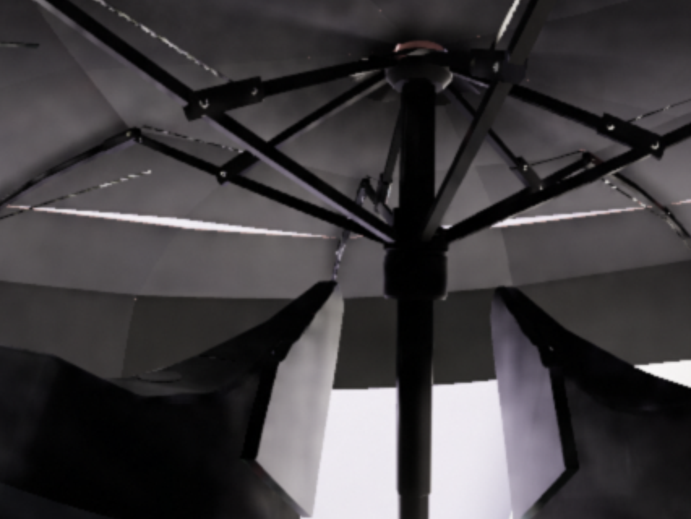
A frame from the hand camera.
What's the depth of the surface at (587, 224) in this frame? Round it. Reply in plain English.
It's 13 inches away.

which is deeper the surface at (657, 102) or the surface at (378, 428)
Reply in plain English.
That would be the surface at (378, 428).

Depth to the surface at (283, 119), please. Round it. Reply in plain English.
7 inches, roughly.

